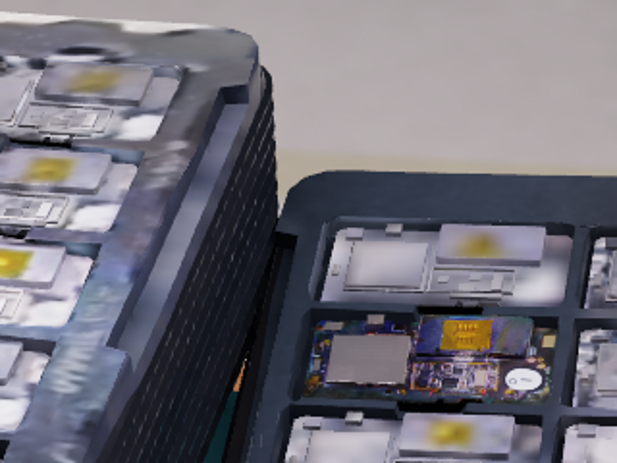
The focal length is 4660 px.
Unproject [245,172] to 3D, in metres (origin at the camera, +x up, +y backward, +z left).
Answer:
(0.031, -2.431, 0.033)

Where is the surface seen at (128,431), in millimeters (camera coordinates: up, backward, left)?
(-95, -2229, 86)

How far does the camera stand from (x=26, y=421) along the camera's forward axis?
219.5cm

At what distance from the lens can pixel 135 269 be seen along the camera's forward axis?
2.292 meters

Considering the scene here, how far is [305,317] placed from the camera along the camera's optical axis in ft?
8.022

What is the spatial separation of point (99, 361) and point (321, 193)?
1.088 ft

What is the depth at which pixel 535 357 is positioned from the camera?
2.408 meters

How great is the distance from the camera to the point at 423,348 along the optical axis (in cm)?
241.4

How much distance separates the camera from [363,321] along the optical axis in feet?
8.014

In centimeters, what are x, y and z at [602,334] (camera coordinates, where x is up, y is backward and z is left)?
(-5.3, -242.0, -15.3)

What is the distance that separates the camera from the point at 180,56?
2.457 m

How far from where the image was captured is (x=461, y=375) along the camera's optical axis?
240.0cm

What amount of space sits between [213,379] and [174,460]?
8.7 centimetres

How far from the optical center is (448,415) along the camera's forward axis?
236.5 cm
